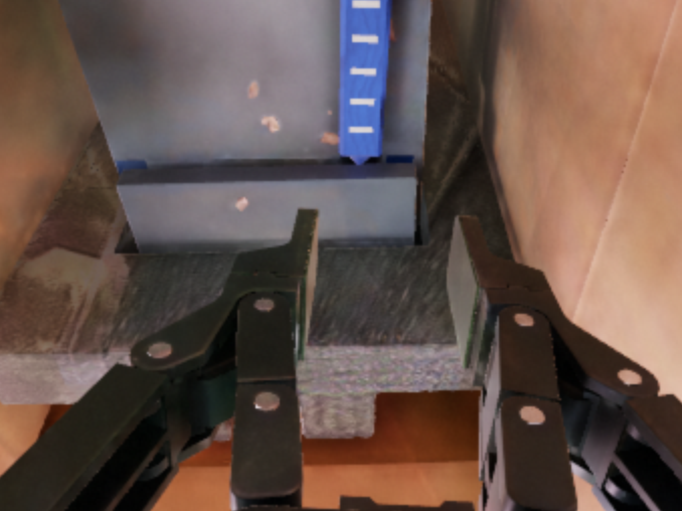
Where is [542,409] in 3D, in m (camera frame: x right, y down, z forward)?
(0.033, 0.025, 0.099)

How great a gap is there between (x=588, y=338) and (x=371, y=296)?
195mm

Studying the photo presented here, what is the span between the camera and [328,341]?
28.9cm

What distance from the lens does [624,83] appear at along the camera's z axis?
19.2cm

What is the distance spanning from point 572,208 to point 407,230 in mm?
108

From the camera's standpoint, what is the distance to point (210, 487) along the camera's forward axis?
0.337 metres

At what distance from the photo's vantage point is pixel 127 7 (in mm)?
278

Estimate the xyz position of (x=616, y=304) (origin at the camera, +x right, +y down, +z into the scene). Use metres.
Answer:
(0.093, 0.017, 0.205)

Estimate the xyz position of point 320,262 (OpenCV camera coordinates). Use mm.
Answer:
(-10, 4, 328)

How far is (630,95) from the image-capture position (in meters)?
0.188

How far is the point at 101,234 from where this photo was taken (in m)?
0.354

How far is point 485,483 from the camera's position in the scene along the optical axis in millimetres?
108

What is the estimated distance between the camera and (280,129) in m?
0.319

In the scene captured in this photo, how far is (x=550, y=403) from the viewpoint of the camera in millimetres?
100

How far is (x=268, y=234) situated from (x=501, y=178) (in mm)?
142
